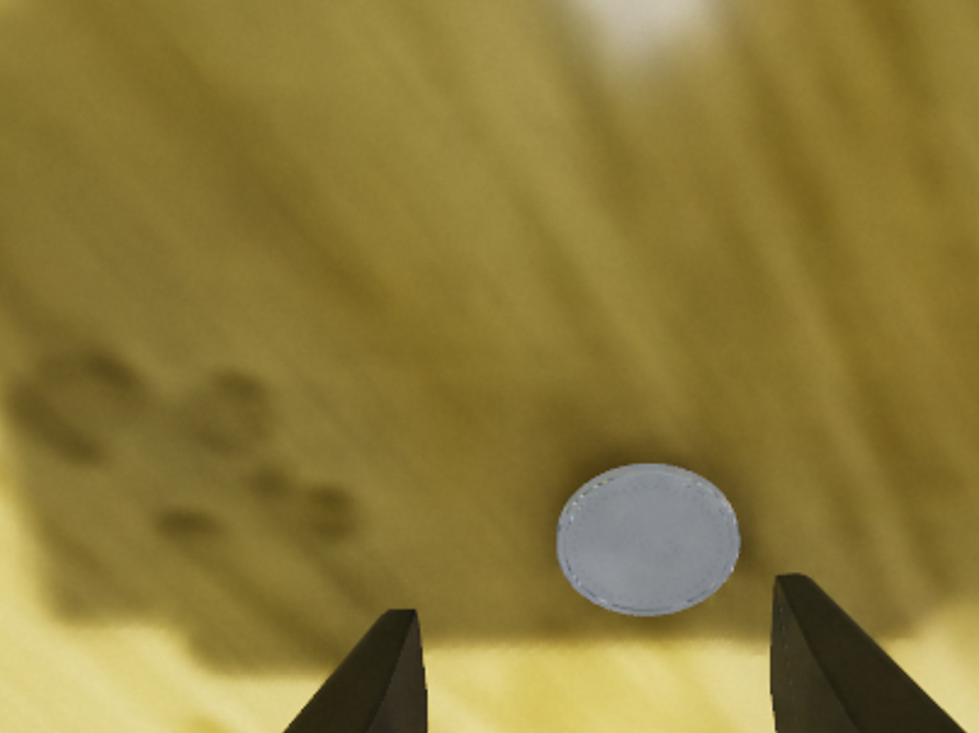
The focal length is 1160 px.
[request] Does aligning the hand with the point at (445, 476) involve moving right?
[reply] no
[request] What's the lateral misalignment of the round grey disc relative to the jaws, in centimetres?
[reply] The TCP must translate sideways to align with the round grey disc, by 0.7 centimeters to the right.
[request] the move, not forward, that aims the claw at the point at (606, 644), in centimetres?
[reply] To line the gripper up with the point at (606, 644), it should move 0.2 centimeters to the right and 1.6 centimeters down.
[request] Tell me the distance from the viewpoint to the point at (606, 644). Use centimetres.
[reply] In camera coordinates, the point at (606, 644) has a depth of 13.4 centimeters.
[request] Looking through the gripper camera, what's the vertical distance between the gripper's aim line and the point at (445, 476), in centimetres?
[reply] According to the wrist camera, the point at (445, 476) sits relative to the claw's center line at 0.7 centimeters up.
